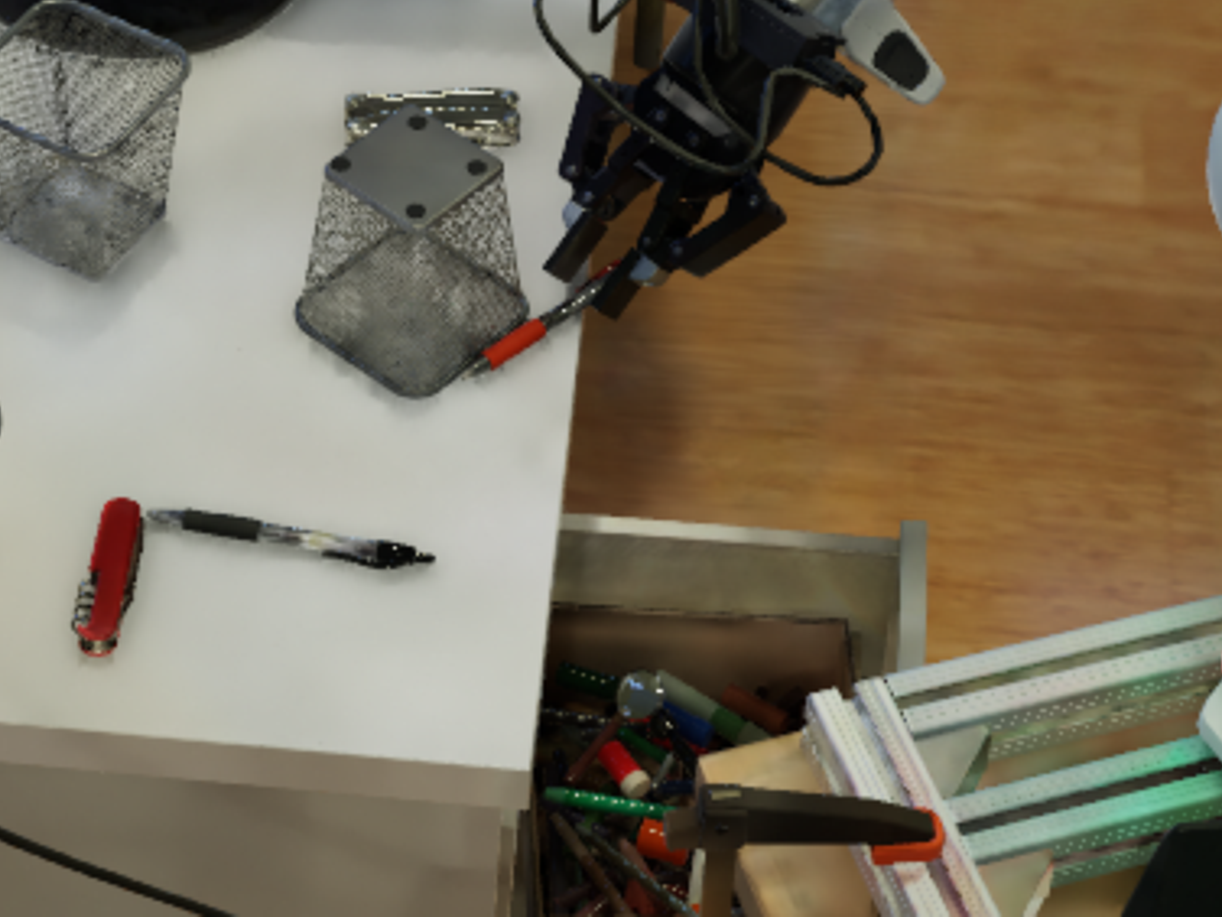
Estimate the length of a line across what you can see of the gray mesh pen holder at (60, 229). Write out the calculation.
Real size ≈ 13.7 cm
Edge pixels: (17, 246), (116, 17)
Size in the image = √((116 − 17)² + (246 − 17)²) = 249 px
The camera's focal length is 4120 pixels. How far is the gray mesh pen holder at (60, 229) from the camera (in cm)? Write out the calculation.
Distance from the camera = focal length × real size / size in the image = 4120 × 13.7 / 249 = 226.7 cm
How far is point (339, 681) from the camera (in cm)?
199.2
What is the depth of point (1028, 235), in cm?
327.1
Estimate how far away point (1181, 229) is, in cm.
328.3
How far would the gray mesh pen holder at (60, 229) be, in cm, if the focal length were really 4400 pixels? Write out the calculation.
Distance from the camera = focal length × real size / size in the image = 4400 × 13.7 / 249 = 242.1 cm
